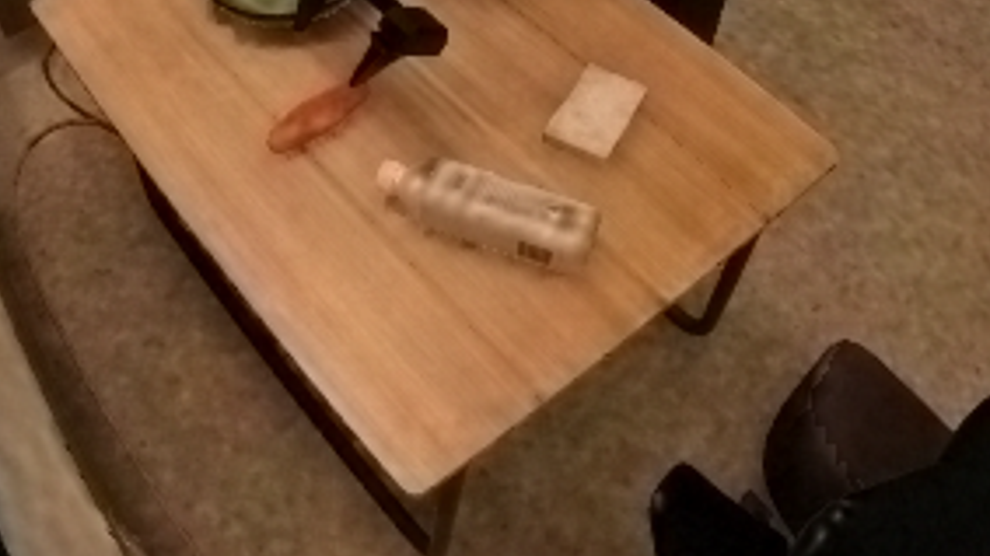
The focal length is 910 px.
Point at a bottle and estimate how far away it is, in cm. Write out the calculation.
Pixel: (484, 204)
Edge pixels: (394, 178), (594, 245)
Span in the image = √((594 − 394)² + (245 − 178)²) = 211 px
Physical span ≈ 19.7 cm
Distance from the camera = focal length × physical span / span in the image = 910 × 19.7 / 211 = 85.0 cm
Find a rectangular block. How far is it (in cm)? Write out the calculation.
Pixel: (603, 127)
Edge pixels: (567, 99), (625, 132)
Span in the image = √((625 − 567)² + (132 − 99)²) = 67 px
Physical span ≈ 7.1 cm
Distance from the camera = focal length × physical span / span in the image = 910 × 7.1 / 67 = 96.4 cm
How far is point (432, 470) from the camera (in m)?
0.737
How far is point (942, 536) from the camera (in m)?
0.709
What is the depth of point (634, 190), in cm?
90.0
